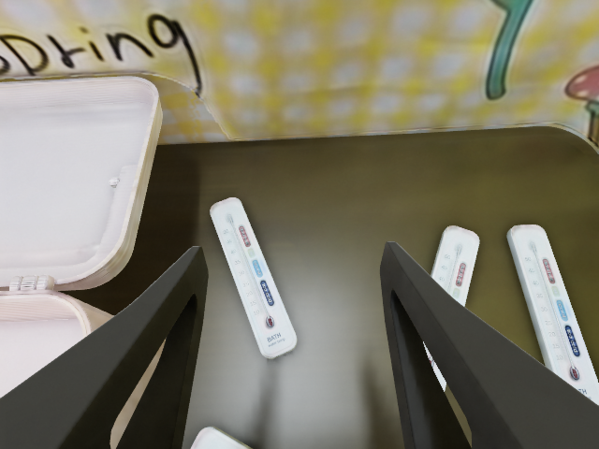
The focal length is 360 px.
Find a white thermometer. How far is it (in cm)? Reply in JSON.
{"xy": [546, 316], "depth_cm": 27.7}
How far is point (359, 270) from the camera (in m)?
0.306
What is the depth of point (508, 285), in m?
0.298
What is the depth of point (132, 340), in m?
0.071
